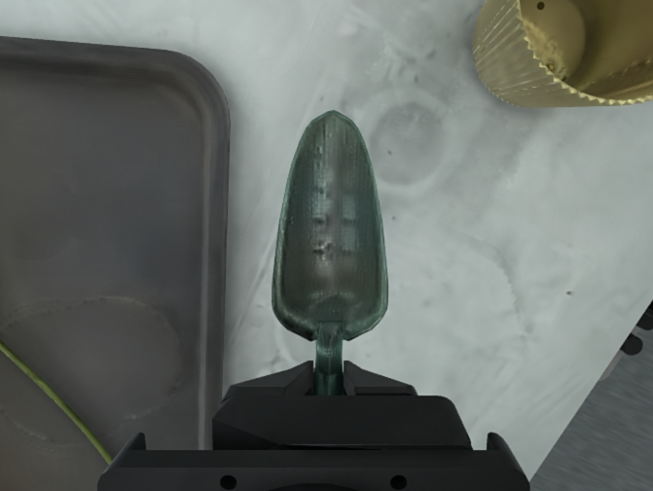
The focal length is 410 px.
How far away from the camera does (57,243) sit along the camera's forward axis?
288mm

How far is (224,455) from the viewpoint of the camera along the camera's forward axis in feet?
0.334

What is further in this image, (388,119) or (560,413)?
(560,413)

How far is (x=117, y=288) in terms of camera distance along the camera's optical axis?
293mm

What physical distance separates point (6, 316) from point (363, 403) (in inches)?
11.77

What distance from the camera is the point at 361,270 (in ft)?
0.615

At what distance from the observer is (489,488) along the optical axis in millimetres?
97

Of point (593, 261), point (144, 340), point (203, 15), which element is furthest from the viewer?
point (144, 340)

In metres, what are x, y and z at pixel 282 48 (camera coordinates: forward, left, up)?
(0.258, 0.028, 0.126)

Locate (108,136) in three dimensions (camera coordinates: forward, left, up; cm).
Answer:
(27.2, 14.2, 7.1)

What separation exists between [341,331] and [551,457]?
121.2cm

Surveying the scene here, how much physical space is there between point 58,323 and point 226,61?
0.218 m

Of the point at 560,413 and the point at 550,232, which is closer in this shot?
the point at 550,232

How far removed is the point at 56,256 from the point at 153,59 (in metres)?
0.152

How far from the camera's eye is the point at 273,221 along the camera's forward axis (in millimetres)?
282

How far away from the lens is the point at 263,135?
27.0cm

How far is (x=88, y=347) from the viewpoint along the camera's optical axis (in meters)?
0.304

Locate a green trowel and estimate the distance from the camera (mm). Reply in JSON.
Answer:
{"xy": [329, 231], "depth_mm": 185}
